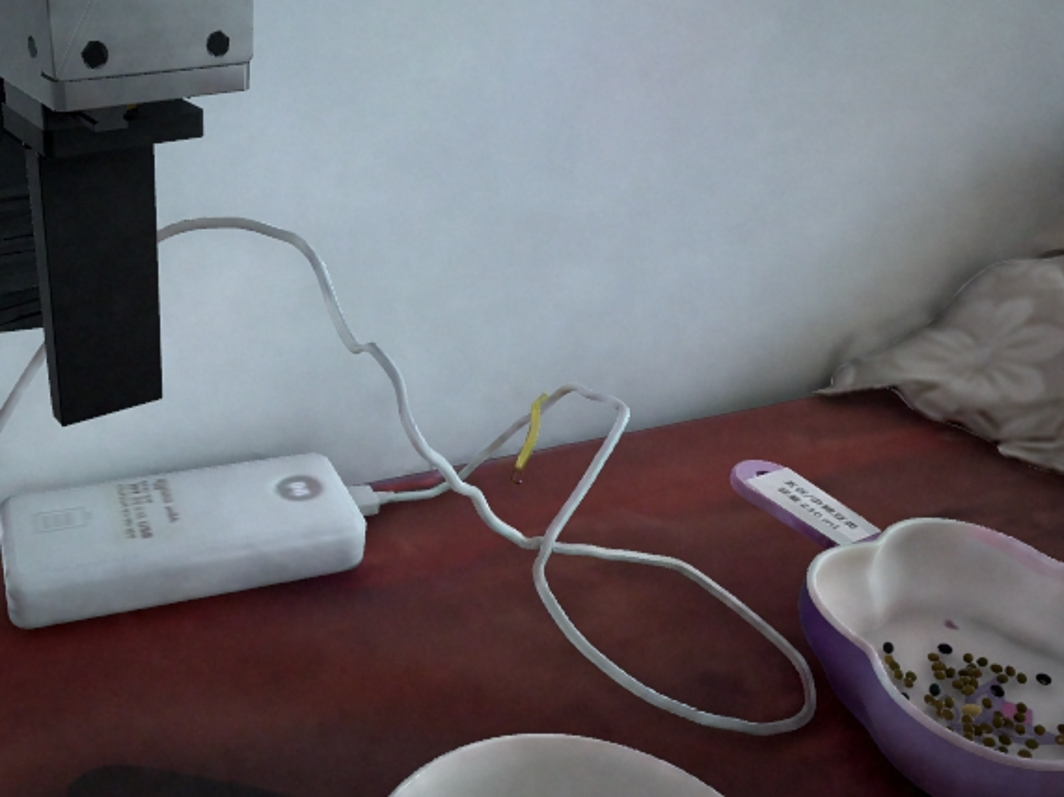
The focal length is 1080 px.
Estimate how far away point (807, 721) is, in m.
0.411
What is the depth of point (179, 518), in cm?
45.9
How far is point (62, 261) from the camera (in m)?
0.259
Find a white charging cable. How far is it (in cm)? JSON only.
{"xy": [545, 544], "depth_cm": 39.8}
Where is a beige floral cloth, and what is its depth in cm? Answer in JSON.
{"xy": [1042, 403], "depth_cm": 60.7}
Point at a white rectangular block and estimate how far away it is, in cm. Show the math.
Pixel: (148, 559)
Endpoints: (3, 564), (361, 513)
Size in the image = sqrt((361 - 3)^2 + (564 - 513)^2) = 362 px
True size: about 14.8 cm
Distance = focal length * true size / size in the image = 1080 * 14.8 / 362 = 44.2 cm
